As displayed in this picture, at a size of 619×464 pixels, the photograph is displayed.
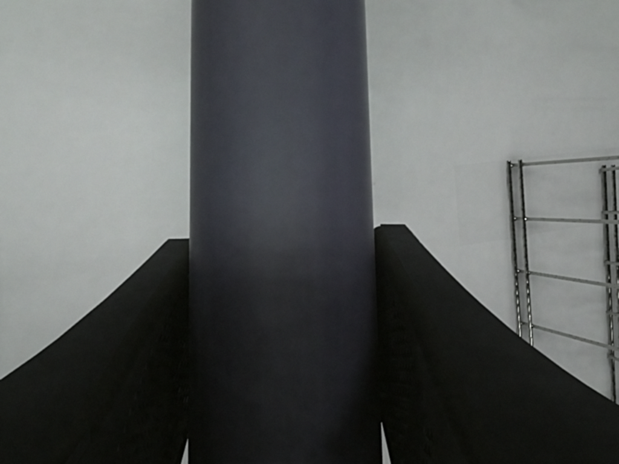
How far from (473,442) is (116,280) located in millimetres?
279

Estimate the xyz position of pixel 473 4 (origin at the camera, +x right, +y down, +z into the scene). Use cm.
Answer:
(10.6, -14.8, 35.1)

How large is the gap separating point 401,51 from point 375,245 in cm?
28.2

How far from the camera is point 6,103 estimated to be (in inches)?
10.74

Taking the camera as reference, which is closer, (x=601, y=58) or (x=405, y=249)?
(x=405, y=249)

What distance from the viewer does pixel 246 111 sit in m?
0.07

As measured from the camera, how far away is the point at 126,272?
0.30m

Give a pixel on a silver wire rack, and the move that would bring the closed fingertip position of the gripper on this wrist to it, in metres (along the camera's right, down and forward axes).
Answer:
(613, 177), offset (0.219, -0.047, 0.284)

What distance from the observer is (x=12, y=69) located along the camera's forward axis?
27.2 centimetres

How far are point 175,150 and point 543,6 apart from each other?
0.27 meters

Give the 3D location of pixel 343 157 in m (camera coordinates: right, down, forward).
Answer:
(0.005, -0.011, 0.077)

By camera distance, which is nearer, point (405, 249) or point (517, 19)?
point (405, 249)

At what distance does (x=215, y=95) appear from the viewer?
7.7 centimetres

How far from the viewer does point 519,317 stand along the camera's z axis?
377 millimetres

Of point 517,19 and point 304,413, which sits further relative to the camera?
point 517,19

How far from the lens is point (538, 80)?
0.37 metres

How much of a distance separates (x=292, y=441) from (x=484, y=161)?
0.33 m

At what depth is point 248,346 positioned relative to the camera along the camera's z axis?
2.79 inches
